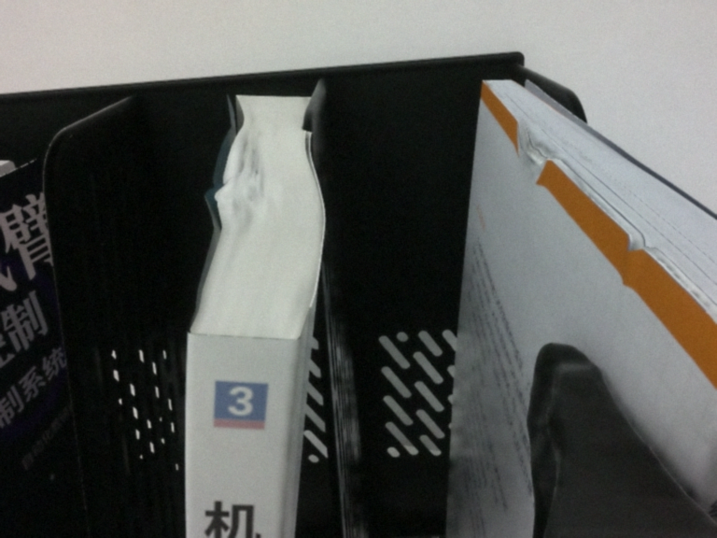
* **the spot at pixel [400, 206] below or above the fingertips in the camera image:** above
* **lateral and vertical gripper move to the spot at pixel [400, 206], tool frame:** 1.3 in left; 0.9 in down
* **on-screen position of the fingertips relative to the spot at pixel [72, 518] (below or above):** above
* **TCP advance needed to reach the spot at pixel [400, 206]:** 6.7 in
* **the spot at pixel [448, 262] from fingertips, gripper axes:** 0.4 in left; 2.0 in down; 6.8 in forward
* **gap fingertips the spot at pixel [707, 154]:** 9.0 in
